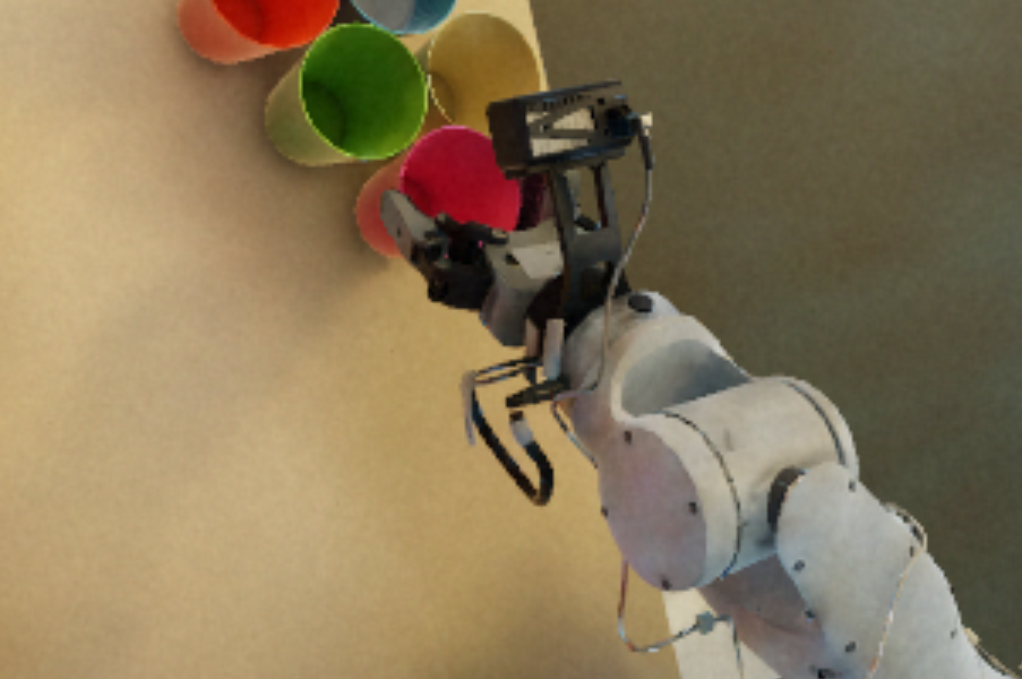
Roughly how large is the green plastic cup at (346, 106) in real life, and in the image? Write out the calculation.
Real size ≈ 9.1 cm
Opposite edges: (294, 159), (405, 48)
Apparent size = sqrt((405 - 294)^2 + (159 - 48)^2) = 157 px
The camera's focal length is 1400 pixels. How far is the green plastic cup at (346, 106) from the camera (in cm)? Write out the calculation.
Distance from the camera = focal length * real size / apparent size = 1400 * 9.1 / 157 = 81.1 cm
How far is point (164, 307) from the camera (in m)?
0.785
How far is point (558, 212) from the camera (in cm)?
65.9
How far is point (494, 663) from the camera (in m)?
0.858
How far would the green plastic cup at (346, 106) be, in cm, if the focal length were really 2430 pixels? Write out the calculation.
Distance from the camera = focal length * real size / apparent size = 2430 * 9.1 / 157 = 140.8 cm
